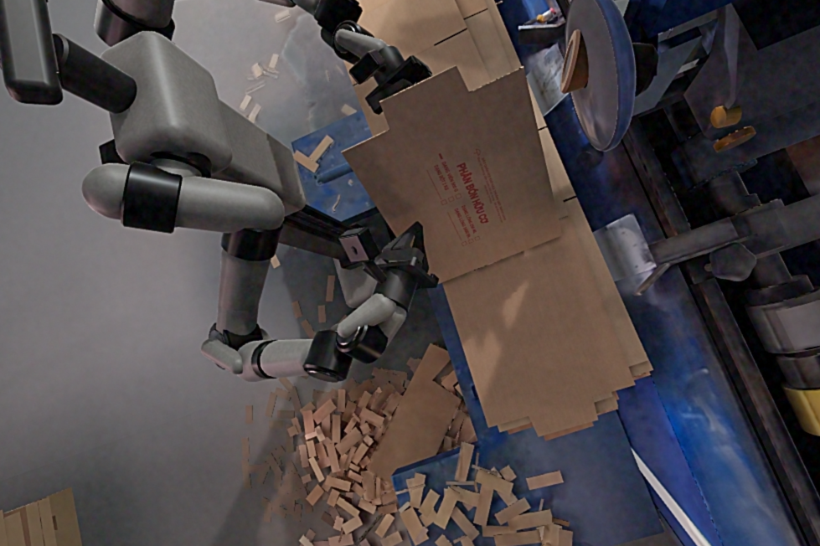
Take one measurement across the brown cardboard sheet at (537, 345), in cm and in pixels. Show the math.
Physical span ≈ 32.6 cm
Opposite edges: (503, 258), (570, 427)
Span in pixels = √((570 - 503)² + (427 - 258)²) = 182 px
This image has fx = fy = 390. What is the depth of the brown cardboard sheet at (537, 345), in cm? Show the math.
Distance from the camera = focal length · physical span / span in pixels = 390 · 32.6 / 182 = 69.9 cm
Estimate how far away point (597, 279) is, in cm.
72.0
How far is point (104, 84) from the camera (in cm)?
51.6
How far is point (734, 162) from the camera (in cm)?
69.5
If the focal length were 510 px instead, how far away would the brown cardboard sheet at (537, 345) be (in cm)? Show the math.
Distance from the camera = focal length · physical span / span in pixels = 510 · 32.6 / 182 = 91.4 cm
